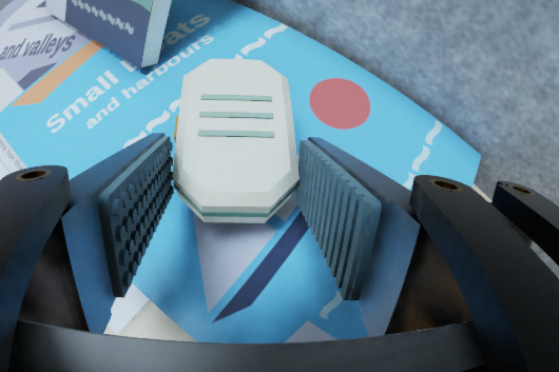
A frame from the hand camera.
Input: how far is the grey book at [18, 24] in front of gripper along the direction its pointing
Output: ~143 mm.
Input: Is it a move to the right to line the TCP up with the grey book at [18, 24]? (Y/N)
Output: N.
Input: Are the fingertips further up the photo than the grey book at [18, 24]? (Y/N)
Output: N.
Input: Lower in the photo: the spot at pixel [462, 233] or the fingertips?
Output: The spot at pixel [462, 233].
